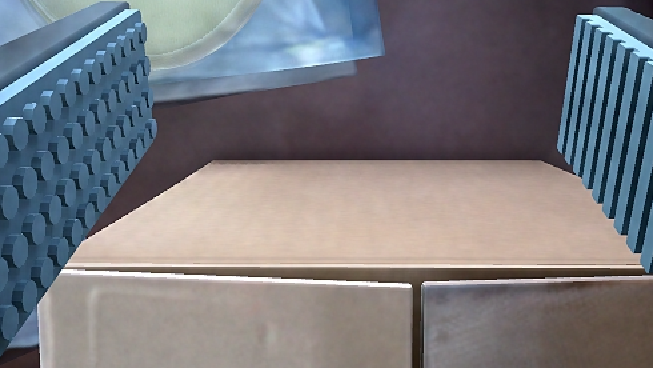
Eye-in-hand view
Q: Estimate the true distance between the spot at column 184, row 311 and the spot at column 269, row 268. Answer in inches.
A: roughly 0.8 in
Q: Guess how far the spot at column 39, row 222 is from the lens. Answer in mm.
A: roughly 69 mm
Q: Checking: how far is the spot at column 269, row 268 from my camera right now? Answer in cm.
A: roughly 15.6 cm
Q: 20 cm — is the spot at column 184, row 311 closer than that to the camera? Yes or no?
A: yes
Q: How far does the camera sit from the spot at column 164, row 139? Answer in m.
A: roughly 0.352 m
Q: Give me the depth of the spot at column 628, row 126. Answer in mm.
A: roughly 82 mm
